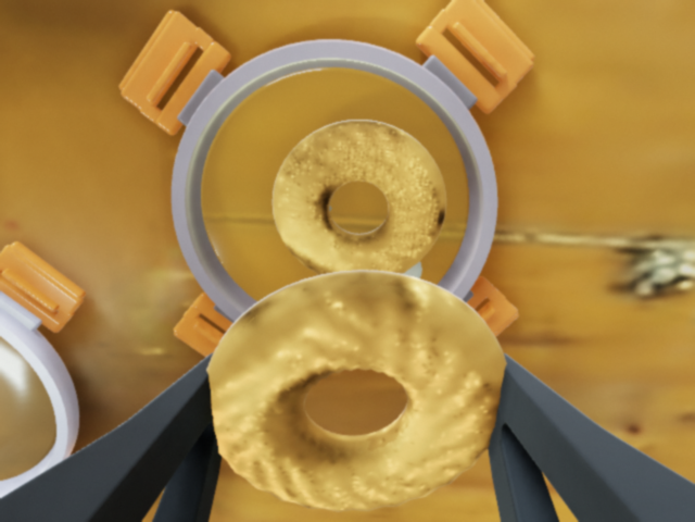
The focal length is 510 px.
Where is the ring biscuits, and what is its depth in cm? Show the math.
Location: (451, 429)
Opposite edges: (211, 409), (503, 371)
Size in the image = √((503 − 211)² + (409 − 371)²) = 294 px
Physical size ≈ 5.7 cm
Depth = focal length × physical size ÷ size in the image = 510 × 5.7 ÷ 294 = 9.9 cm
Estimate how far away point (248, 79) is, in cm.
16.6
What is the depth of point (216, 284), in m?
0.20
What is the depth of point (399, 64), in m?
0.16
